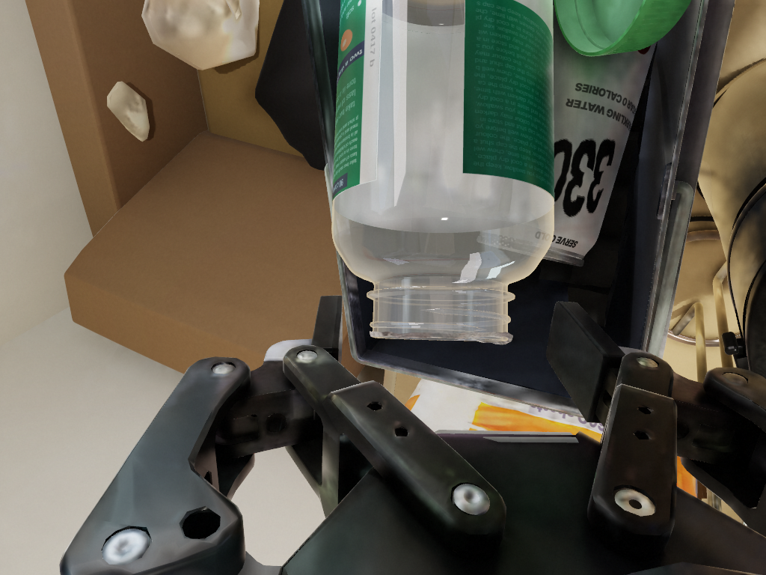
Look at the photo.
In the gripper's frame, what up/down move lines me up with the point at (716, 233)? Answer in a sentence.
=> In the gripper's own frame, the vertical correction needed to align with the point at (716, 233) is 6.2 cm down.
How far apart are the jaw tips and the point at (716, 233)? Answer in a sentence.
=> The point at (716, 233) lies roughly 44.2 cm from the fingertips.
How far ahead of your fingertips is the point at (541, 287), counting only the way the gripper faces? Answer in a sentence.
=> Measured along the approach axis, the fingertips are short of the point at (541, 287) by 13.8 cm.
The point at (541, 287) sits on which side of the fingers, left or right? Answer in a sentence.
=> To bring the tool in line with the point at (541, 287), nudge it right.
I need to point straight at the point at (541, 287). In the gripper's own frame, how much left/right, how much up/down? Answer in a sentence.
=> To center the point at (541, 287) on the tool axis, the gripper moves 8.4 cm right and 4.6 cm down.
